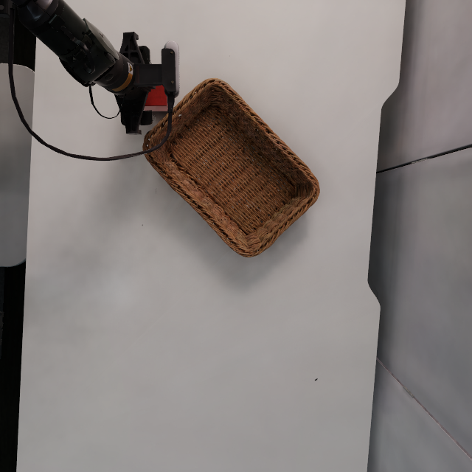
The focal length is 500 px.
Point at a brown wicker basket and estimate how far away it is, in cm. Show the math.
Pixel: (184, 185)
Edges: (191, 206), (271, 129)
Size in the image = sqrt((271 - 191)^2 + (206 - 129)^2) = 111 px
True size: about 20.0 cm
Depth = focal length * true size / size in the image = 500 * 20.0 / 111 = 90.1 cm
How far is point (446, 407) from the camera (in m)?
0.717
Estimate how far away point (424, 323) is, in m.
0.817
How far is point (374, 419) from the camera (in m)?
1.050
